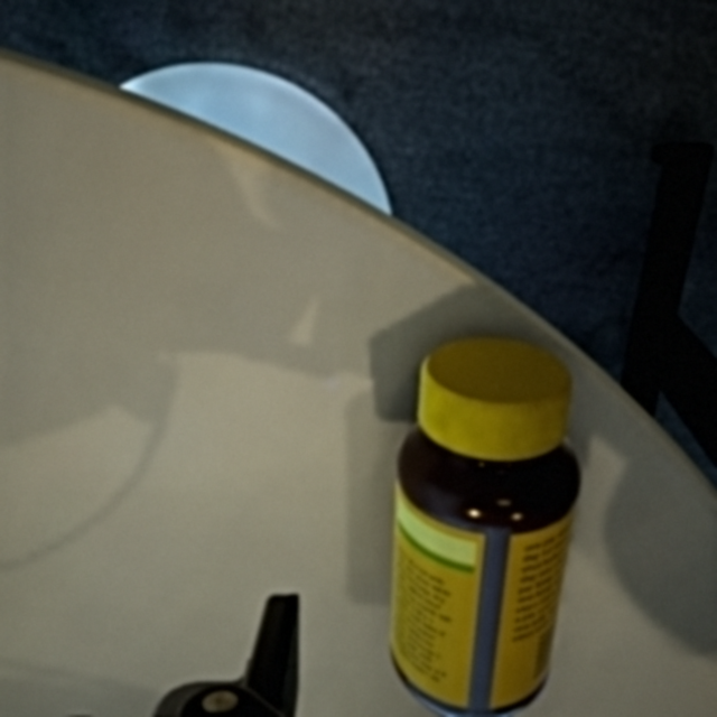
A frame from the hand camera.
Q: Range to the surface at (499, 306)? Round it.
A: 0.21 m
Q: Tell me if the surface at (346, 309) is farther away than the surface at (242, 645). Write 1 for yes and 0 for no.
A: 0
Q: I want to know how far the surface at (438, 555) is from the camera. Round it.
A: 0.20 m
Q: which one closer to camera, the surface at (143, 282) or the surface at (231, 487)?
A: the surface at (143, 282)
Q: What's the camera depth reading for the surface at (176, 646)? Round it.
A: 0.28 m
